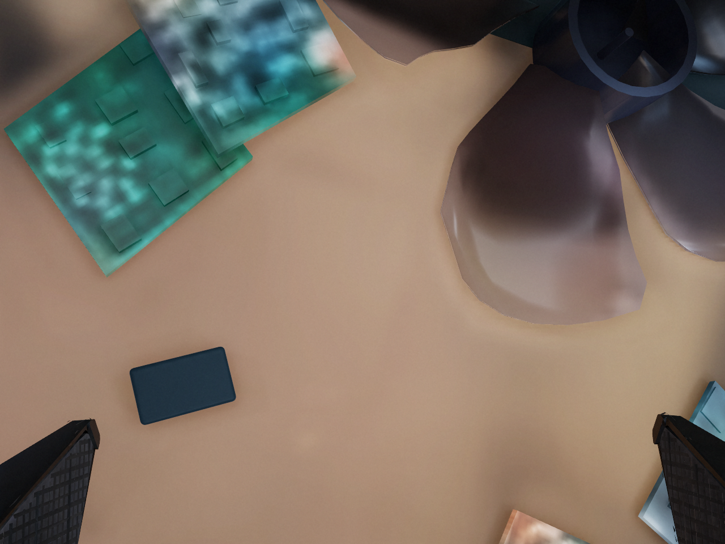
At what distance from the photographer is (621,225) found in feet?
0.582

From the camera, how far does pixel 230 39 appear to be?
0.171 meters

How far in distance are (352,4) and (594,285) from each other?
0.088 metres

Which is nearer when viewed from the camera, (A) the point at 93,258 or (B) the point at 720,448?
(B) the point at 720,448

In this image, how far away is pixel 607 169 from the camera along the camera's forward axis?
0.591 feet

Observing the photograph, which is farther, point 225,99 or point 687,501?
point 225,99

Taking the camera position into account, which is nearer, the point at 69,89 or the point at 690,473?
the point at 690,473

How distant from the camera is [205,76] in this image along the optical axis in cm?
16.9

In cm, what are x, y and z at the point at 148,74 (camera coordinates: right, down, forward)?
(-4.9, -4.5, 17.0)

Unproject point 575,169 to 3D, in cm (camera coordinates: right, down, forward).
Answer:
(5.2, -2.5, 18.1)

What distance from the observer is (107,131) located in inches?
6.50

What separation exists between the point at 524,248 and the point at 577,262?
1.3cm

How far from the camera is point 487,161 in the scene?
0.184 m

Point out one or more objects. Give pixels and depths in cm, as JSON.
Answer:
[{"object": "green circuit board", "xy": [109, 125], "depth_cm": 16.5}, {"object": "small dark blue block", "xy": [195, 375], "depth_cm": 15.6}]

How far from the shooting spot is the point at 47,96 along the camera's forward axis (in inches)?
6.43

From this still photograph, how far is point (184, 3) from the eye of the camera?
17.1 cm

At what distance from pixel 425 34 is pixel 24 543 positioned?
136mm

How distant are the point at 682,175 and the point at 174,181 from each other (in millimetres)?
129
